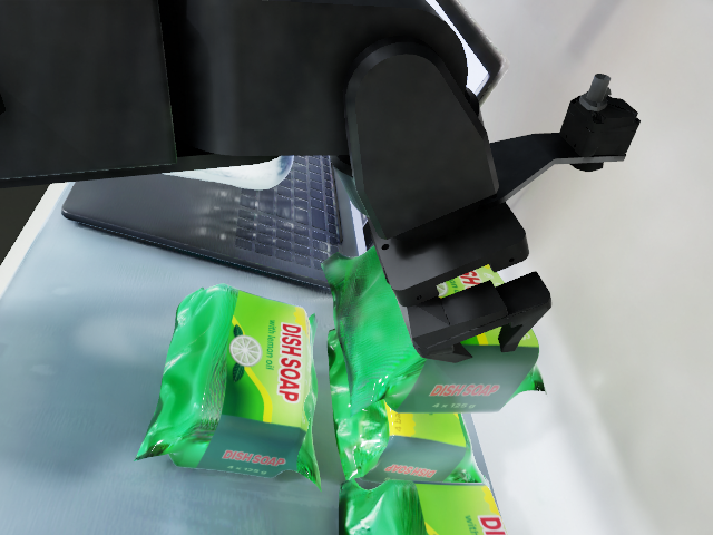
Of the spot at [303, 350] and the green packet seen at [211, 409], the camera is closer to the green packet seen at [211, 409].
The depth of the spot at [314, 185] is 0.62m.
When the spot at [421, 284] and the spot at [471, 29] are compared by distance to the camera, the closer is the spot at [421, 284].
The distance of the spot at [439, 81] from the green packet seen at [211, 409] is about 0.22m.
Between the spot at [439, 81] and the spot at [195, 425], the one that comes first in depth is the spot at [439, 81].
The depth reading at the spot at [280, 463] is 0.34m.
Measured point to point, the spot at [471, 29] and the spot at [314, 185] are 0.25m apart.
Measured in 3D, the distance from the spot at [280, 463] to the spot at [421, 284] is 0.16m.
